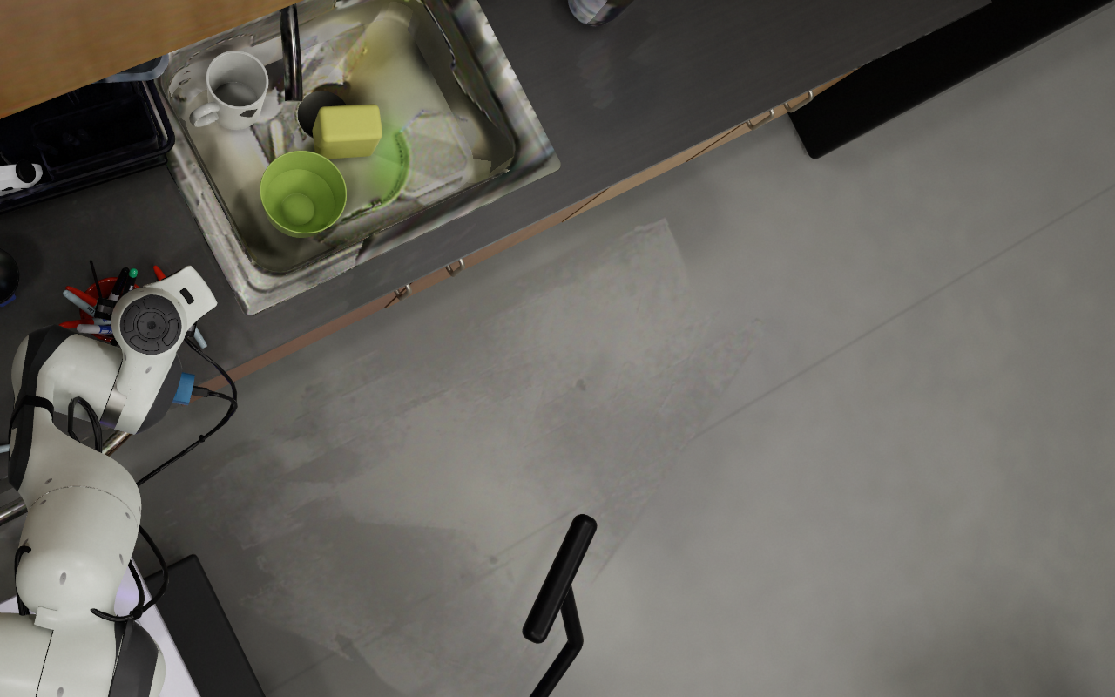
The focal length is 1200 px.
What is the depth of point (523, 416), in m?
2.841
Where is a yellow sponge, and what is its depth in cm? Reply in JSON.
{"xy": [347, 129], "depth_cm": 195.5}
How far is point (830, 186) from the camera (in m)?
3.158
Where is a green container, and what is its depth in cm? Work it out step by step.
Pixel: (316, 198)
Edge pixels: (283, 154), (322, 231)
Size in the image = √((322 − 283)² + (231 − 154)²) = 86 px
Real size ≈ 14.0 cm
Depth = focal length × real size ÷ size in the image = 1200 × 14.0 ÷ 86 = 195.3 cm
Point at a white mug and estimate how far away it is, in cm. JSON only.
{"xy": [248, 85], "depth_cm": 202.7}
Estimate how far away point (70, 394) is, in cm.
140.4
